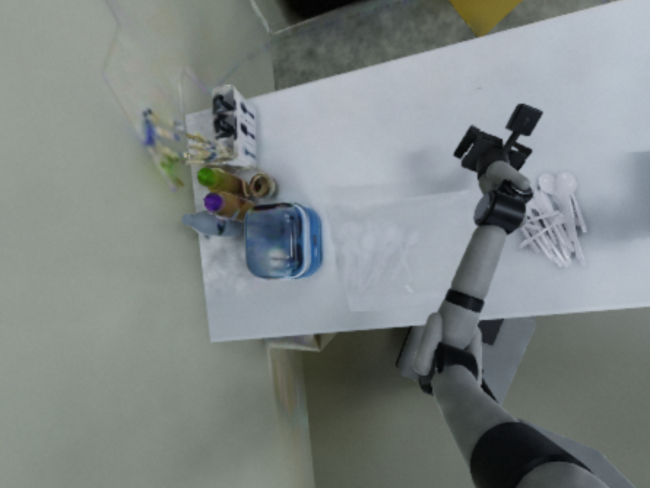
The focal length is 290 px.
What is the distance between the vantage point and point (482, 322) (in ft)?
3.89

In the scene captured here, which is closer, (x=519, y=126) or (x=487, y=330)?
(x=519, y=126)

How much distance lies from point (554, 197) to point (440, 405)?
0.60 m

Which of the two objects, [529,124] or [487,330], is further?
[487,330]

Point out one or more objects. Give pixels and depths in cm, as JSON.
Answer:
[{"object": "blue domed container", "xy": [279, 238], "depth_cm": 71.6}, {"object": "white utensil caddy", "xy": [240, 113], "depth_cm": 82.8}, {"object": "blue lidded container", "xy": [313, 244], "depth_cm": 78.7}, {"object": "purple capped sauce bottle", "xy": [237, 206], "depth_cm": 79.2}, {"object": "green capped sauce bottle", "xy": [228, 178], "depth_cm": 79.7}]

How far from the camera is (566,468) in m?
0.20

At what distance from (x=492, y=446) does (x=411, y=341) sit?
3.559 ft

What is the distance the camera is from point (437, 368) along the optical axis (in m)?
0.43

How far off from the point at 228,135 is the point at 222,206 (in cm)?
19.6

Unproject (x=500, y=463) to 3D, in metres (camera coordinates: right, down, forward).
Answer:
(0.154, 0.196, 0.230)

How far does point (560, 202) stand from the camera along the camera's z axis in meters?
0.68

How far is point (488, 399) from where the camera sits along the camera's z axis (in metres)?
0.33

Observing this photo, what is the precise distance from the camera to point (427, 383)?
1.434ft

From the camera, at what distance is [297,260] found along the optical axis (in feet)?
2.36

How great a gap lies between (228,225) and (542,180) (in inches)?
31.92

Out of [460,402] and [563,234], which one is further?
[563,234]

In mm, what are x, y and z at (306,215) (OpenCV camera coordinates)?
(-48, -65, 769)

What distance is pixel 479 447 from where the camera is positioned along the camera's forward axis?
10.25 inches
